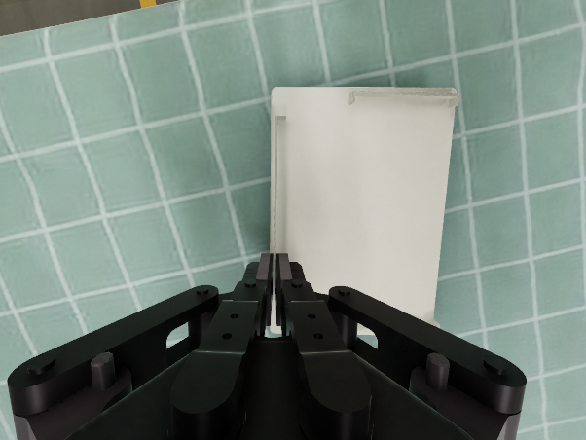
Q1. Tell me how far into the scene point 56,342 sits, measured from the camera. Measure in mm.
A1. Somewhere near 183 millimeters.

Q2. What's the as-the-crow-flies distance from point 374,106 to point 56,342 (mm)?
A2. Roughly 253 millimeters in a straight line.

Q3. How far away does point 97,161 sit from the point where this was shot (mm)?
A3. Somewhere near 159 millimeters.

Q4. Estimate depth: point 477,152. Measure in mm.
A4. I'd estimate 179 millimeters.

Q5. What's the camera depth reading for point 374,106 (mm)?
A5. I'd estimate 142 millimeters.

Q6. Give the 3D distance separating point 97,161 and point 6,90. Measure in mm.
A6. They're about 63 millimeters apart.

